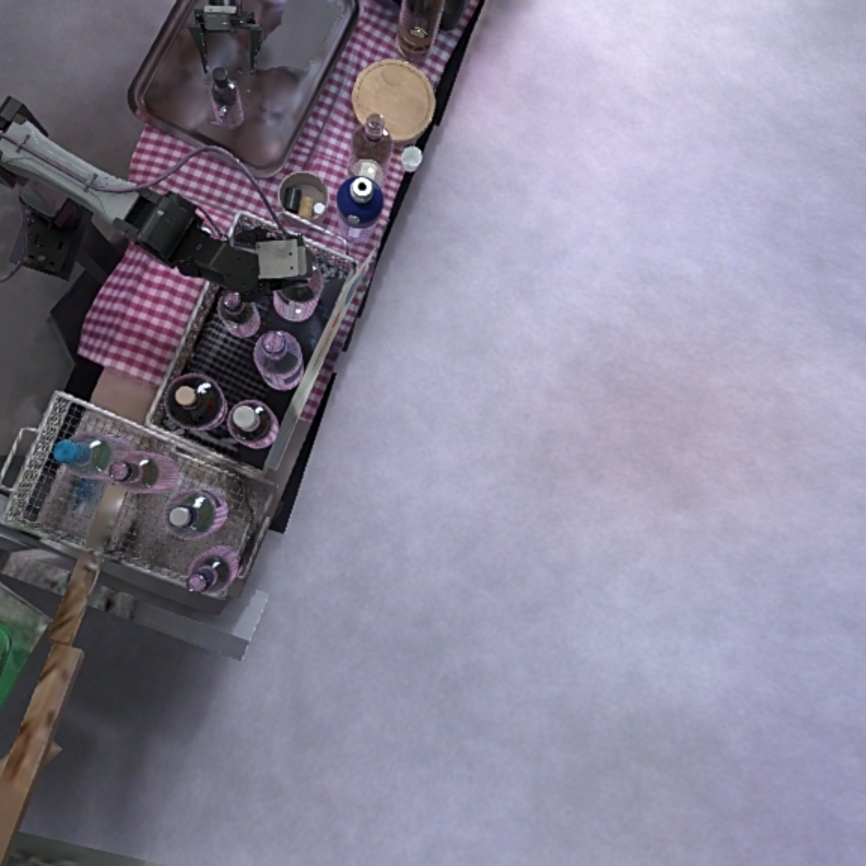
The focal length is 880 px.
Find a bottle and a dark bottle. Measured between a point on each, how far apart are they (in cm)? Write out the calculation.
Bottle: pixel (417, 42), depth ≈ 163.9 cm
Dark bottle: pixel (197, 417), depth ≈ 141.3 cm
Difference in the image plane ≈ 77.6 cm
Depth difference = 163.9 − 141.3 = 22.6 cm
Distance = √(difference in the image plane² + depth difference²) = √(77.6² + 22.6²) = 80.8 cm
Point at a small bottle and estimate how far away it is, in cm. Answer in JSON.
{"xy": [226, 102], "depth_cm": 153.4}
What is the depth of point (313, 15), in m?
1.685
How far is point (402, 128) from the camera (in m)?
1.667
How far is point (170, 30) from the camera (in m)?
1.636
